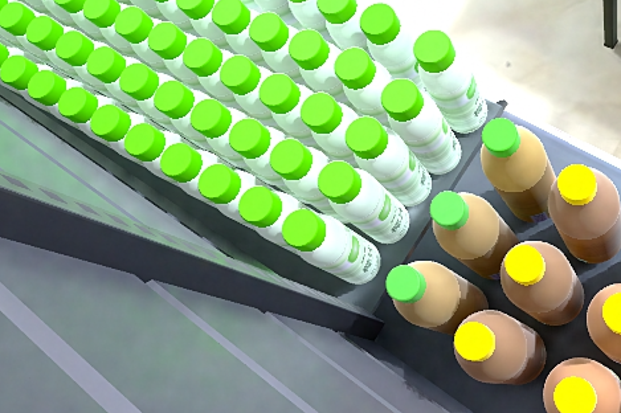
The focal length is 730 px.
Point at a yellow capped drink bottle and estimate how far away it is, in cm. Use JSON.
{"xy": [580, 197], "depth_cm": 57.1}
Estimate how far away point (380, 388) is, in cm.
56.2
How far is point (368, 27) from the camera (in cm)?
72.5
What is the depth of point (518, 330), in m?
0.617
